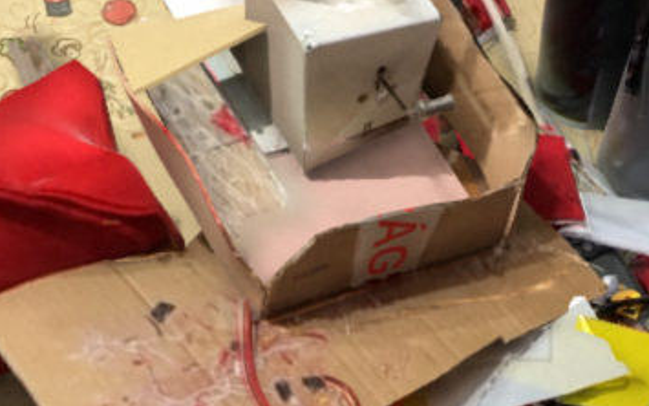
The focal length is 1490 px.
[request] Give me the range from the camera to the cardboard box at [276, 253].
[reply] 31.3 inches
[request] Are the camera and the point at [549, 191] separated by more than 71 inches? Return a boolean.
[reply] false
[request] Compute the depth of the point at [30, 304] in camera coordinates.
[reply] 30.0 inches
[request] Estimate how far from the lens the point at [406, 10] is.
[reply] 31.0 inches
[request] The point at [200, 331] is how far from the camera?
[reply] 30.1 inches
